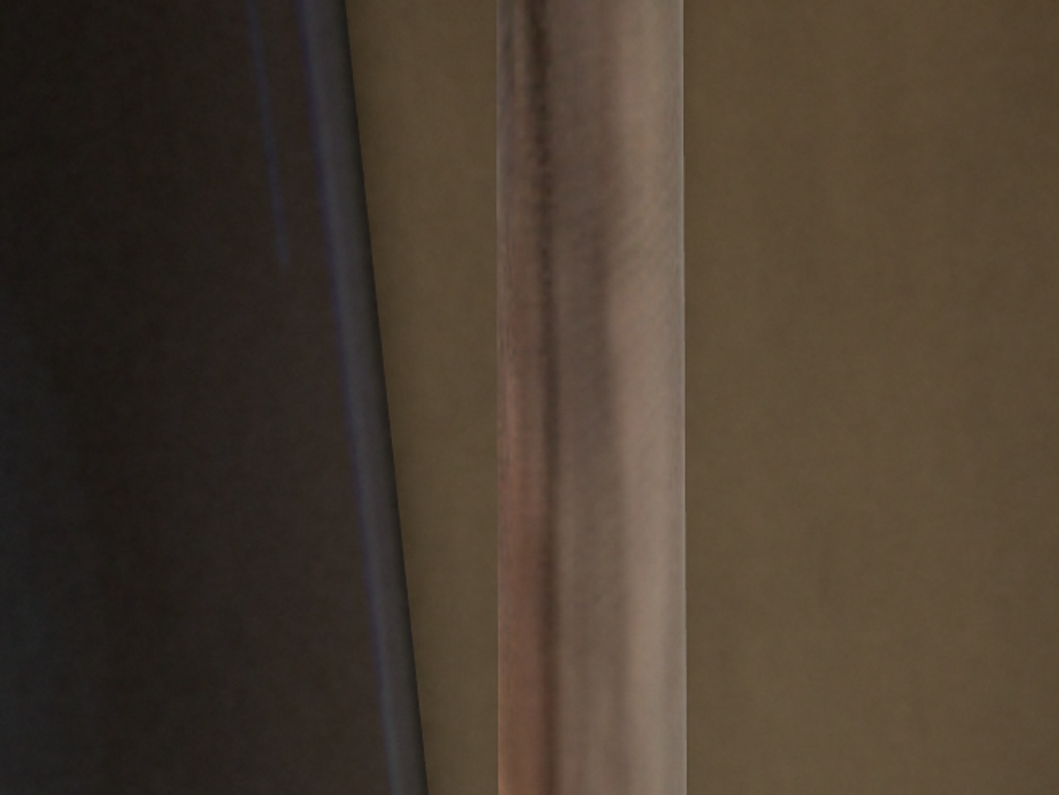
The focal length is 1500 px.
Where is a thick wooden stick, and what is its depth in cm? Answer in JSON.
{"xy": [598, 221], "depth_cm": 8.3}
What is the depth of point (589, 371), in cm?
8.3
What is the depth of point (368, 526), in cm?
18.5
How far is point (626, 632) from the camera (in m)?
0.08
